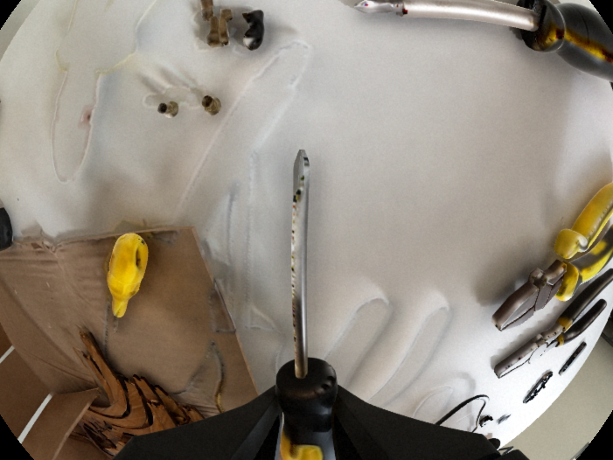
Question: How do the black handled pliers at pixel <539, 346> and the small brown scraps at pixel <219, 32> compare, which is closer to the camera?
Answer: The small brown scraps

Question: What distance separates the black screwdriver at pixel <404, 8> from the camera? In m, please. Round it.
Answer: 0.05 m

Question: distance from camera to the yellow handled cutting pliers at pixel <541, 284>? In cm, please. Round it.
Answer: 8 cm

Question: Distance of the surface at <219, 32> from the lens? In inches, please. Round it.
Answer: 2 in

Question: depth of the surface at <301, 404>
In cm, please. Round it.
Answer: 7 cm

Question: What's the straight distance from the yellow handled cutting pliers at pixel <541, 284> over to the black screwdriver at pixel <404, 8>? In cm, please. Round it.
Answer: 13 cm

